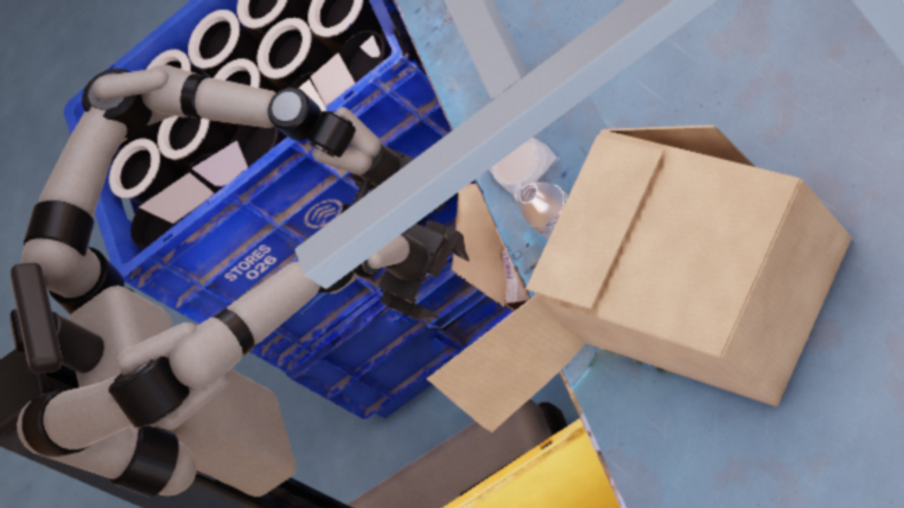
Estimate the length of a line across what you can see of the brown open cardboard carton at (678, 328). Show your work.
Actual size ~ 38.3 cm
Edge pixels: (549, 238), (780, 399)
Size in the image = sqrt((780 - 549)**2 + (399 - 238)**2) = 282 px
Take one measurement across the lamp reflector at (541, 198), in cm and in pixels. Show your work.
Actual size ~ 6.6 cm
Edge pixels: (541, 182), (541, 227)
Size in the image = 227 - 182 = 45 px
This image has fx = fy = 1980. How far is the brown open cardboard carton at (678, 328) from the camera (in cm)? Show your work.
Depth = focal length * actual size / size in the image = 1980 * 38.3 / 282 = 268.9 cm
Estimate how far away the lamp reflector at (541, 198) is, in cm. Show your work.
Depth = focal length * actual size / size in the image = 1980 * 6.6 / 45 = 290.4 cm
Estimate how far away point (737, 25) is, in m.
2.900
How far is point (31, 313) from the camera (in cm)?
268.2
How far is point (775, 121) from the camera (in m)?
2.801
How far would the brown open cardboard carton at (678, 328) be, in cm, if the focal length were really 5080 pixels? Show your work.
Depth = focal length * actual size / size in the image = 5080 * 38.3 / 282 = 689.9 cm
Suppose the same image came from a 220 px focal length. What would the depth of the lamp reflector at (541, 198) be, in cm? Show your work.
Depth = focal length * actual size / size in the image = 220 * 6.6 / 45 = 32.3 cm
